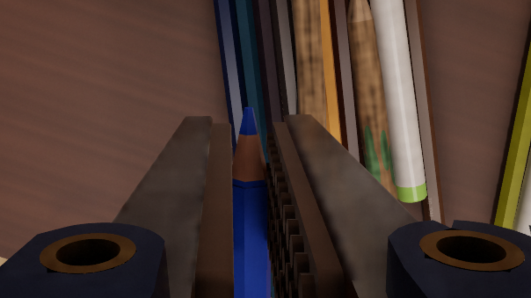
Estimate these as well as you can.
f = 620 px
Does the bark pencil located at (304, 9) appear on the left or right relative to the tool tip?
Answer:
Right.
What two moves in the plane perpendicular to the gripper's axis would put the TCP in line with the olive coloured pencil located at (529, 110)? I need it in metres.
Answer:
0.110 m right; 0.016 m down.
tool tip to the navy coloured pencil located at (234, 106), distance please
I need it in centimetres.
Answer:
14.0 cm.
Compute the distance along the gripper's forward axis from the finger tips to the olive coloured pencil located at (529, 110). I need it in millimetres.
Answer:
139 mm.
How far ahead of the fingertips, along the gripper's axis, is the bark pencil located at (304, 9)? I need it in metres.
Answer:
0.130 m.
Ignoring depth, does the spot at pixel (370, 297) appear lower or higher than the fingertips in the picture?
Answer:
Lower.
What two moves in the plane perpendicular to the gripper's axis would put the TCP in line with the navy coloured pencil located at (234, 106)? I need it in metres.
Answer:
0.001 m left; 0.015 m down.
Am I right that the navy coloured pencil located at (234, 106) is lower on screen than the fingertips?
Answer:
No.
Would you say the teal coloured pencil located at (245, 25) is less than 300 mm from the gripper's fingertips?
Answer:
Yes.
